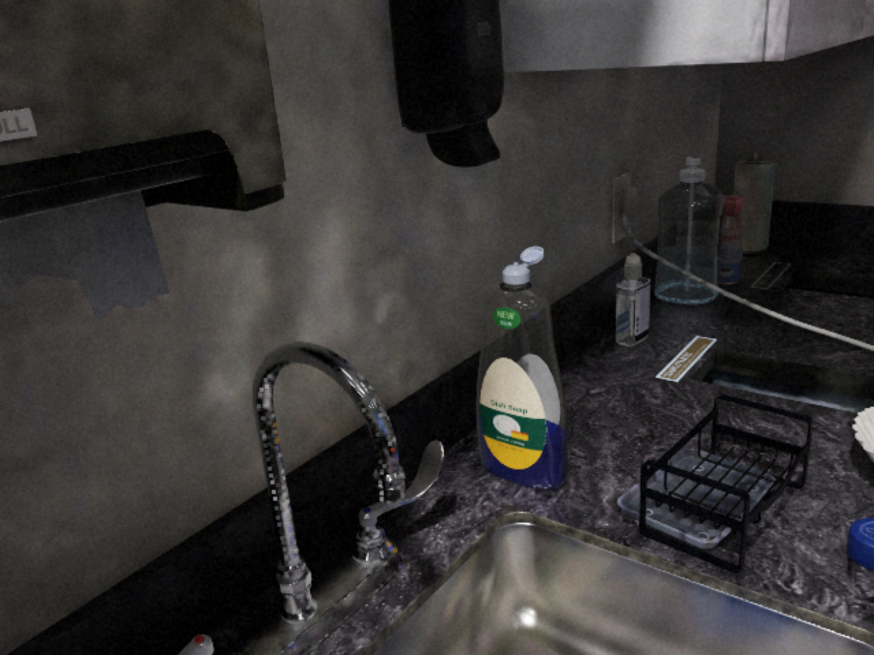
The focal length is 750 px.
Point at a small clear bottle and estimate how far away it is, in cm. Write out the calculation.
Position in the image: (626, 317)
Edge pixels: (632, 252), (632, 346)
Size in the image = 346 − 252 = 94 px
True size ≈ 15.5 cm
Distance from the camera = focal length × true size ÷ size in the image = 750 × 15.5 ÷ 94 = 123.7 cm
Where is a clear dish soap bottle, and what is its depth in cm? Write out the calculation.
Position in the image: (531, 408)
Edge pixels: (476, 386), (562, 386)
Size in the image = 562 − 476 = 86 px
True size ≈ 10.1 cm
Distance from the camera = focal length × true size ÷ size in the image = 750 × 10.1 ÷ 86 = 88.1 cm
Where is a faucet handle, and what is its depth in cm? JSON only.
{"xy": [434, 455], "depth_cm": 77.4}
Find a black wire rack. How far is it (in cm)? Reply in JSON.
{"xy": [713, 485], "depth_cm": 70.7}
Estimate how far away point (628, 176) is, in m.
1.334
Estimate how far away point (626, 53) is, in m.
0.852
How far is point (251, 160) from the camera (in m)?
0.409
